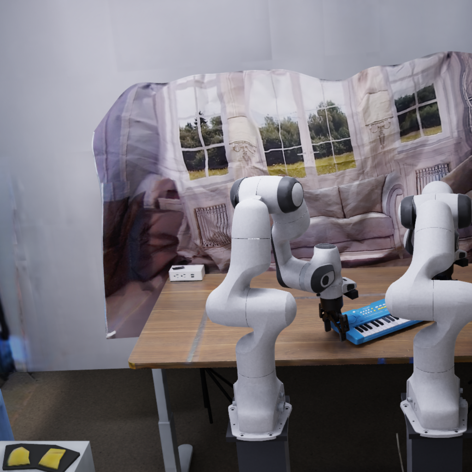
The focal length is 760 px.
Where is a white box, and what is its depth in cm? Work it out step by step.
Location: (195, 271)
Endpoints: (168, 273), (205, 272)
Size in the image = √((205 − 168)² + (273 − 272)²) = 37 px
True size ≈ 15.4 cm
Distance from the camera = focal length × true size ÷ size in the image = 760 × 15.4 ÷ 37 = 316.3 cm
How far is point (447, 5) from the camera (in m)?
3.537
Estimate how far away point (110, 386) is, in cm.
413.3
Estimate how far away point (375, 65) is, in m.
3.651
